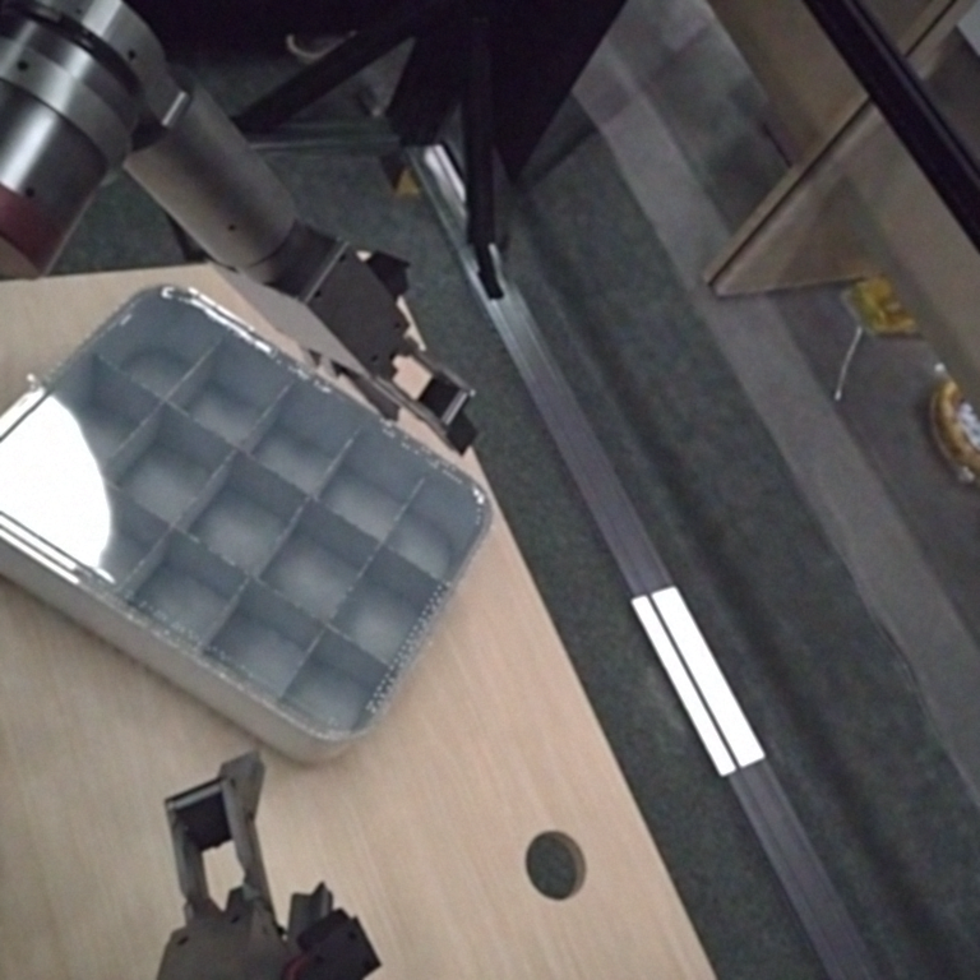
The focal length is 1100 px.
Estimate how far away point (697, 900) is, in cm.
148.7
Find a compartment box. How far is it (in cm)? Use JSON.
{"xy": [171, 668], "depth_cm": 71.0}
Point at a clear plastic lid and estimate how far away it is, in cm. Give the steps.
Location: (366, 544)
Edge pixels: (32, 370), (444, 636)
Apparent size = sqrt((444 - 32)^2 + (636 - 370)^2) = 490 px
True size: about 32.2 cm
Distance from the camera = focal length * true size / apparent size = 1100 * 32.2 / 490 = 72.3 cm
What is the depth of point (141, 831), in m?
0.691
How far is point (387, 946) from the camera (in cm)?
71.5
